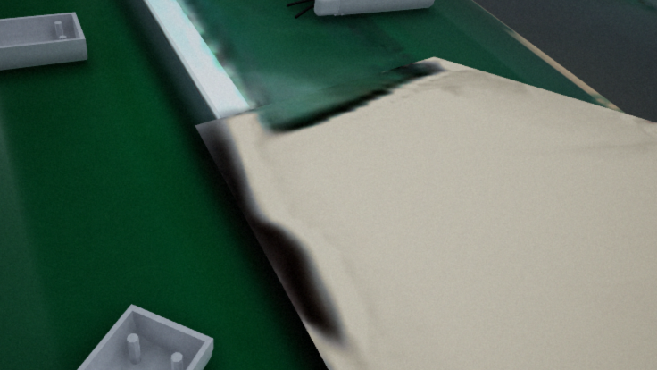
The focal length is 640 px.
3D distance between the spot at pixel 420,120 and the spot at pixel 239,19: 7.4 inches
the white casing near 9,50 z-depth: 17.4 inches
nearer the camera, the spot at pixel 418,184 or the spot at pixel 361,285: The spot at pixel 361,285
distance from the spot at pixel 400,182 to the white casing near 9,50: 11.1 inches
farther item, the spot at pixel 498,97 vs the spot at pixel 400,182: The spot at pixel 498,97
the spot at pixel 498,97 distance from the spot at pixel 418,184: 5.2 inches
